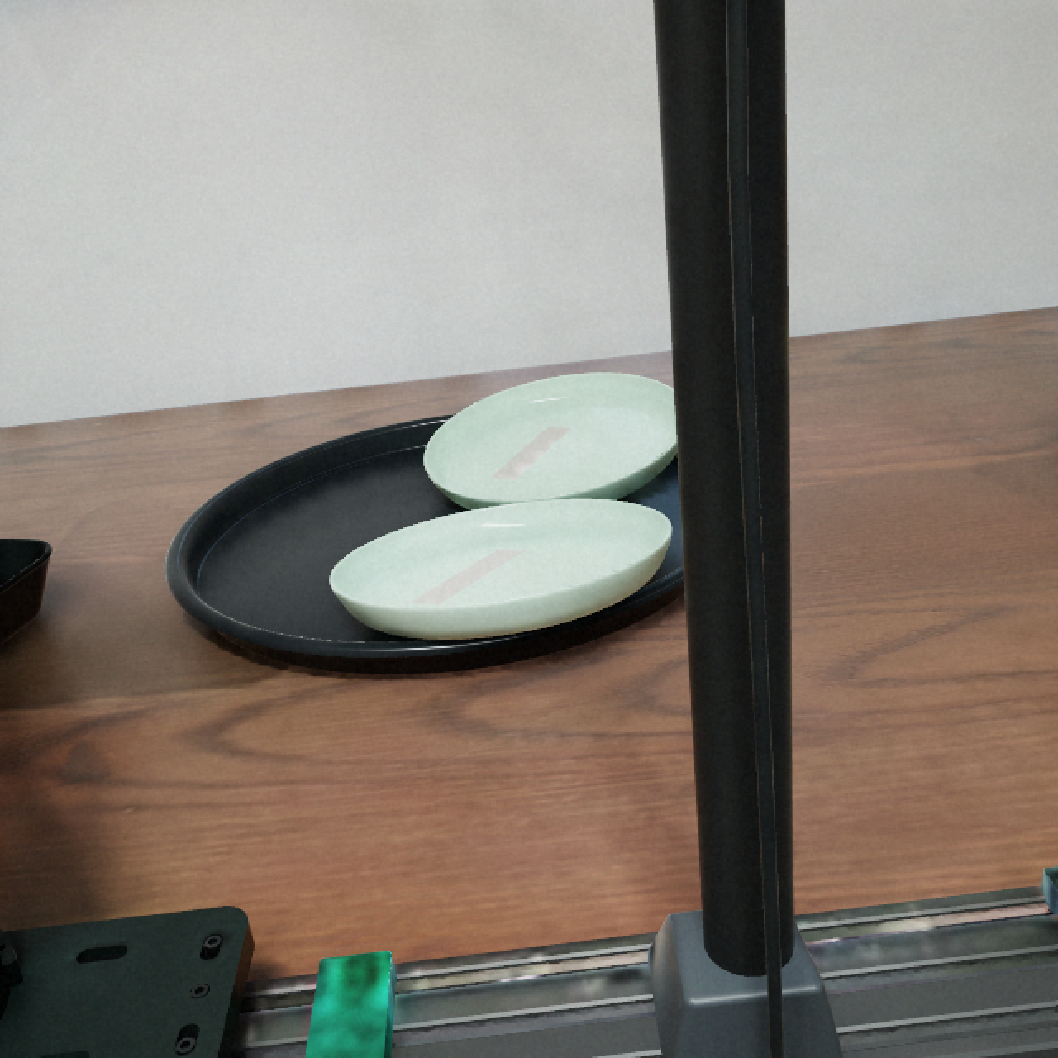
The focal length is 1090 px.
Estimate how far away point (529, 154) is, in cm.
97.0
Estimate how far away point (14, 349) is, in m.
1.02
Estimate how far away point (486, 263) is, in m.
1.01
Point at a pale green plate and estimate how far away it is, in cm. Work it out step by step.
Pixel: (404, 574)
Edges: (337, 597), (669, 542)
Apparent size = sqrt((669 - 337)^2 + (597 - 542)^2) = 337 px
True size: about 18.2 cm
Depth = focal length * true size / apparent size = 1090 * 18.2 / 337 = 58.9 cm
